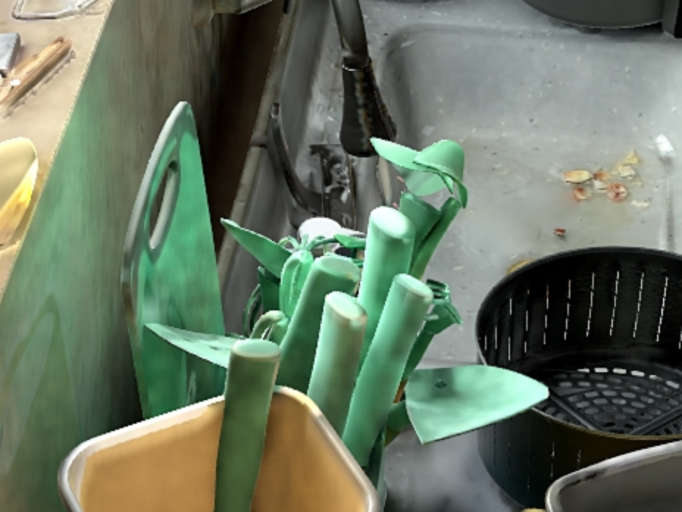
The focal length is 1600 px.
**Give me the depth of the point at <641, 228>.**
It's about 1.546 m away.

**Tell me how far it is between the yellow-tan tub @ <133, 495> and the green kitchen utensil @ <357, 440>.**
About 0.148 m, straight-line.

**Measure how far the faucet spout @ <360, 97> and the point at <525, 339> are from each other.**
Looks like 0.226 m.

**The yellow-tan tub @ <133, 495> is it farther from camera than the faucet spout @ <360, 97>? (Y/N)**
N

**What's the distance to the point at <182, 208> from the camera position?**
0.964 m, roughly.

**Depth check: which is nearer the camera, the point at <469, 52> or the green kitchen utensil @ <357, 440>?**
The green kitchen utensil @ <357, 440> is closer.

